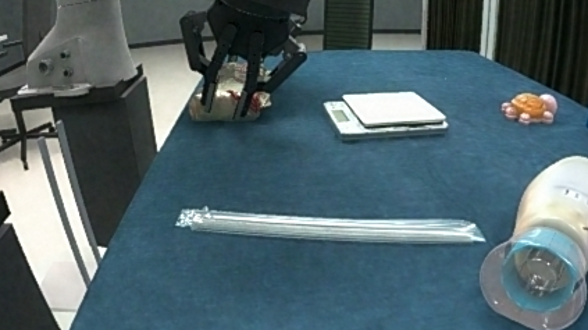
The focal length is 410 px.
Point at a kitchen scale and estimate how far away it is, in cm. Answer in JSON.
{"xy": [426, 121], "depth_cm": 41.8}
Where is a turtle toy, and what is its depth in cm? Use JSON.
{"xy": [533, 109], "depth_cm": 44.8}
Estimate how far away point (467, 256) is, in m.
0.241
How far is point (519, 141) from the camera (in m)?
0.403
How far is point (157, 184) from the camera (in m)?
0.344
